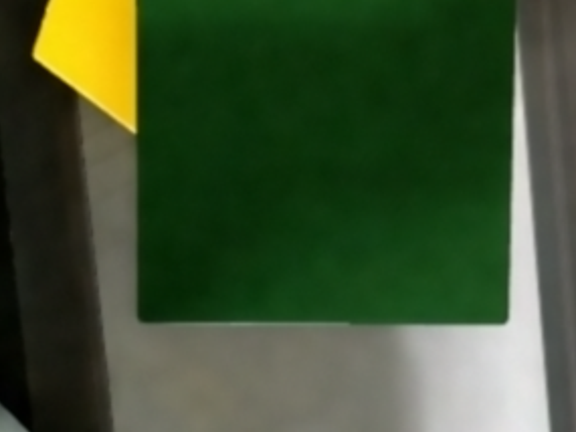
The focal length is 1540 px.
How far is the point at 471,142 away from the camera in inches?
4.11

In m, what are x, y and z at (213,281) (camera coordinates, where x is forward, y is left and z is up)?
(0.105, 0.005, -0.004)

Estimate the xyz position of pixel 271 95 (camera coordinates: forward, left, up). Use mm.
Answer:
(103, 1, 8)

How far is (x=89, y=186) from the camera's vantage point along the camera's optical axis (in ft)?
0.592

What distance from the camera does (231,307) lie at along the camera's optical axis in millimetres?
105

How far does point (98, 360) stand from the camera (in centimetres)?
18.1

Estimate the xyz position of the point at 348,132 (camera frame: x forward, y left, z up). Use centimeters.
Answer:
(10.4, -0.4, 0.6)

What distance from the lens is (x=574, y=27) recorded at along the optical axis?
0.577 ft

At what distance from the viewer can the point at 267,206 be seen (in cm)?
10.4

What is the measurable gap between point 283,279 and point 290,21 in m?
0.017

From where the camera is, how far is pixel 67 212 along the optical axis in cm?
17.8

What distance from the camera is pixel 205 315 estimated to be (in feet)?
0.344

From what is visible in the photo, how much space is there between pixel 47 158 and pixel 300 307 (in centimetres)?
7.8

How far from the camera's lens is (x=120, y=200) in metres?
0.181
